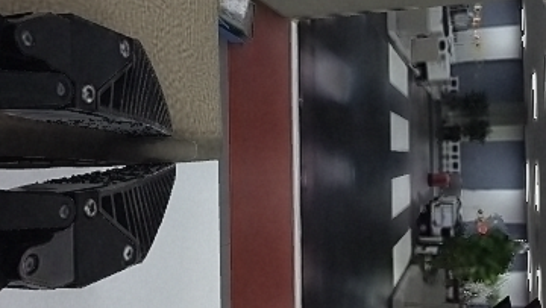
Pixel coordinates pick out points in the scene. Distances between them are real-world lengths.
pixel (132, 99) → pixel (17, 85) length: 49 millimeters
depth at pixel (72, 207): 129 millimeters
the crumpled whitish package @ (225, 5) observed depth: 2087 millimeters
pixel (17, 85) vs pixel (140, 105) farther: pixel (140, 105)
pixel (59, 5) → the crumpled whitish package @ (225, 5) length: 1990 millimeters
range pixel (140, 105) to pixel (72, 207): 48 millimeters
